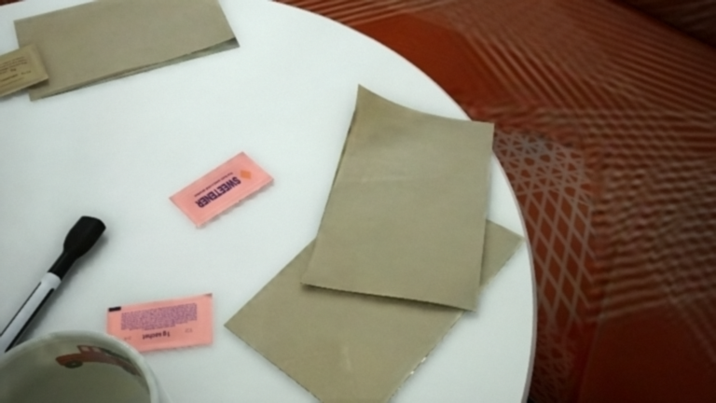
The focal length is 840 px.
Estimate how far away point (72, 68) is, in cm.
66.0
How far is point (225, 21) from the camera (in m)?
0.691
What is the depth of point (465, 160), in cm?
57.8
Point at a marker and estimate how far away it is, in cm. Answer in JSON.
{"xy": [17, 328], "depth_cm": 49.3}
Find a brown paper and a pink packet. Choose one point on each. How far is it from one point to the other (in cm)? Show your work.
Brown paper: at (431, 253), depth ≈ 52.7 cm
Pink packet: at (213, 201), depth ≈ 56.2 cm
Offset in the image plane ≈ 14.6 cm
Depth offset = 56.2 - 52.7 = 3.5 cm
Distance = √(offset in the image plane² + depth offset²) = √(14.6² + 3.5²) = 15.0 cm
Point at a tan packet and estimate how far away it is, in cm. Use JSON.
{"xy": [20, 72], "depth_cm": 65.1}
